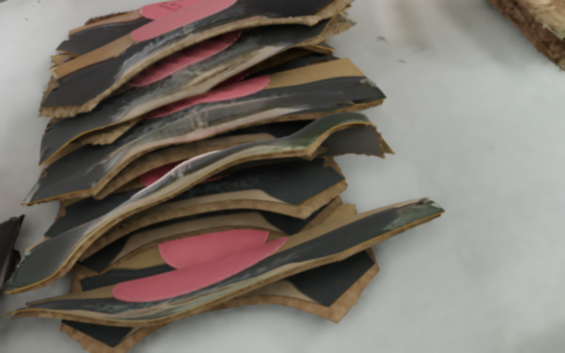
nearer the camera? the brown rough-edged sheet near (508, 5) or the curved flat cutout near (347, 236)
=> the curved flat cutout
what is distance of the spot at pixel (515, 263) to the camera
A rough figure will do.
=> 61 cm
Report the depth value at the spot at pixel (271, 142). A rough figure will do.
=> 57 cm
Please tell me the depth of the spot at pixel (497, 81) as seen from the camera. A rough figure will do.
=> 73 cm
